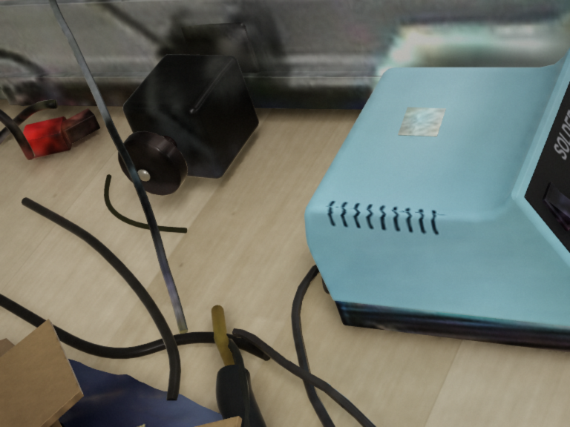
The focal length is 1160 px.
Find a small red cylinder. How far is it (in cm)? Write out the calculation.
Position in the image: (56, 140)
Endpoints: (58, 117), (67, 151)
Apparent span = sqrt((67 - 58)^2 + (151 - 117)^2) = 35 px
Actual span: about 2.3 cm
Distance from the camera = focal length * actual span / apparent span = 1160 * 2.3 / 35 = 76.2 cm
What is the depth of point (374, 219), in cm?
50.7
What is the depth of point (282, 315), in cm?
58.9
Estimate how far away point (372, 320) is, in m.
0.56
